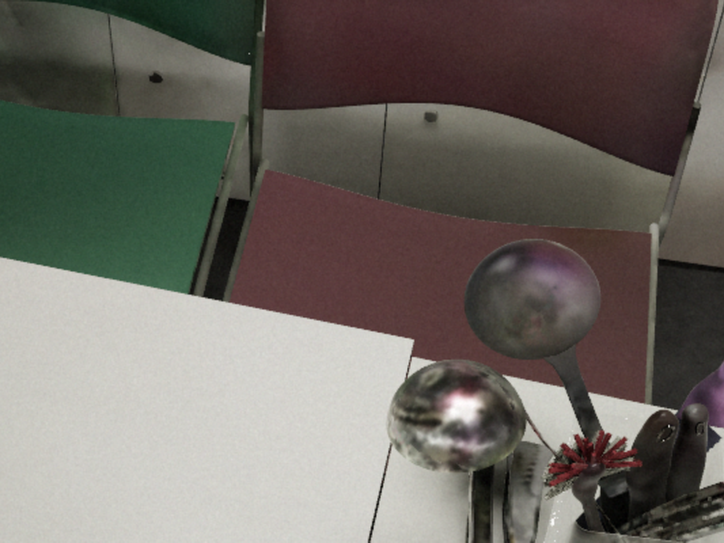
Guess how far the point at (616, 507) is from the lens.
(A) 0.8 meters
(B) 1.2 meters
(B) 1.2 meters
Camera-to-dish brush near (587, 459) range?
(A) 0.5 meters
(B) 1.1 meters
(B) 1.1 meters
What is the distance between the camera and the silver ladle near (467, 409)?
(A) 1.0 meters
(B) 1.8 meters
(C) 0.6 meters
(A) 1.0 meters
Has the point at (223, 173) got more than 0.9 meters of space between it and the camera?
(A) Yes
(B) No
(A) Yes
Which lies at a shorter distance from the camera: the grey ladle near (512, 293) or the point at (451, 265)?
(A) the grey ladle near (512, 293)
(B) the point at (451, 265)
(A) the grey ladle near (512, 293)
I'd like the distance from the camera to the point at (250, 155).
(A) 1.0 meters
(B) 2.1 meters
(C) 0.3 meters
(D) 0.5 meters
(B) 2.1 meters
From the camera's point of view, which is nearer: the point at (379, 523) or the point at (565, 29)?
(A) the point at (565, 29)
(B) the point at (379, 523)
(B) the point at (379, 523)
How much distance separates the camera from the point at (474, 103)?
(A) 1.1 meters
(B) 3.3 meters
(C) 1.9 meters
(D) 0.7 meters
(C) 1.9 meters
